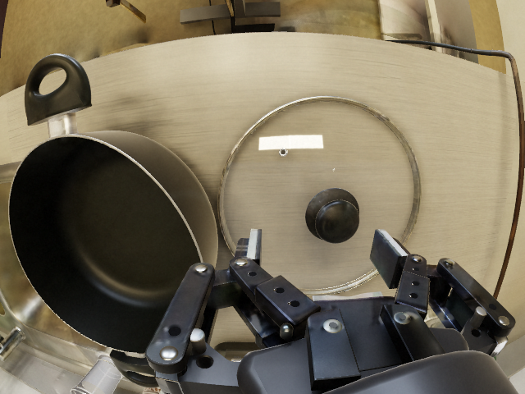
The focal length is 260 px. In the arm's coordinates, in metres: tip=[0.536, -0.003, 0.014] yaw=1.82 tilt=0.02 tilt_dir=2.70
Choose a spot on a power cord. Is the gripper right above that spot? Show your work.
Power cord: at (516, 216)
Where the gripper would land: (298, 196)
Error right in the image ≈ 0.333 m
Error up in the image ≈ -0.017 m
Image right, in the arm's axes = (cos(yaw), sin(yaw)) = (cos(1.82), sin(1.82)) = (-0.247, 0.969)
Image up, in the arm's axes = (-sin(yaw), cos(yaw)) = (-0.969, -0.247)
Move = error right × image right + error up × image up = 0.333 × (-0.247, 0.969) + (-0.017) × (-0.969, -0.247) = (-0.066, 0.327) m
New position = tip + move = (0.536, -0.003) + (-0.066, 0.327) = (0.470, 0.324) m
Length of the move = √((-0.066)² + 0.327²) = 0.334 m
Lined up (within 0.02 m)? 0.334 ≥ 0.02, so no
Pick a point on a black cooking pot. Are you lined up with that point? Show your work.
Black cooking pot: at (89, 231)
Where the gripper would land: (298, 196)
Error right in the image ≈ -0.279 m
Error up in the image ≈ -0.063 m
Image right, in the arm's axes = (cos(yaw), sin(yaw)) = (cos(1.82), sin(1.82)) = (-0.247, 0.969)
Image up, in the arm's axes = (-sin(yaw), cos(yaw)) = (-0.969, -0.247)
Move = error right × image right + error up × image up = -0.279 × (-0.247, 0.969) + (-0.063) × (-0.969, -0.247) = (0.130, -0.255) m
New position = tip + move = (0.536, -0.003) + (0.130, -0.255) = (0.666, -0.258) m
Length of the move = √(0.130² + (-0.255)²) = 0.286 m
Lined up (within 0.02 m)? 0.286 ≥ 0.02, so no
